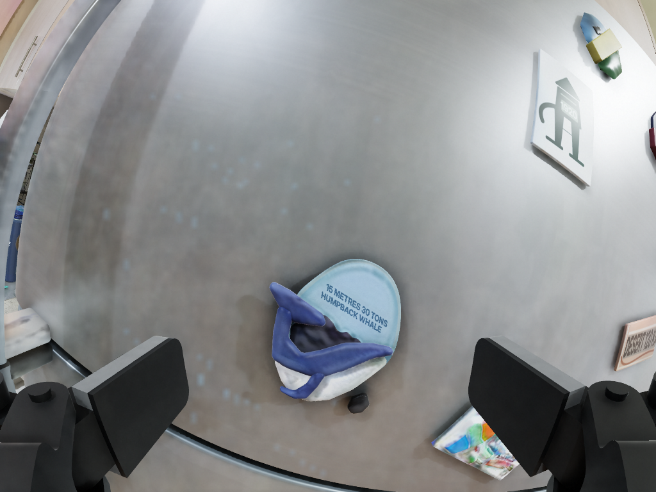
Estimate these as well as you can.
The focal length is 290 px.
Input: When you look at this photo, can you tell me which of the two, the rectangular magnet at (x=630, y=343) or pixel (x=75, y=58), is positioned farther away from the camera that took it? Answer in a sentence.
Output: Between the rectangular magnet at (x=630, y=343) and pixel (x=75, y=58), the greater distance from the camera belongs to the rectangular magnet at (x=630, y=343).
Input: what is distance of pixel (x=319, y=412) to the camera
Tell me briefly.
Output: The camera sees pixel (x=319, y=412) at a depth of 14cm.
Input: How far is the white flat rectangular block at (x=555, y=138) to the rectangular magnet at (x=630, y=343)? Answer in a sentence.
Output: The straight-line distance between the white flat rectangular block at (x=555, y=138) and the rectangular magnet at (x=630, y=343) is 18cm.
Input: If I'm looking through this camera, how far away is pixel (x=139, y=110)? Answer in a sentence.
Output: From where the picture was taken, pixel (x=139, y=110) is about 13cm away.
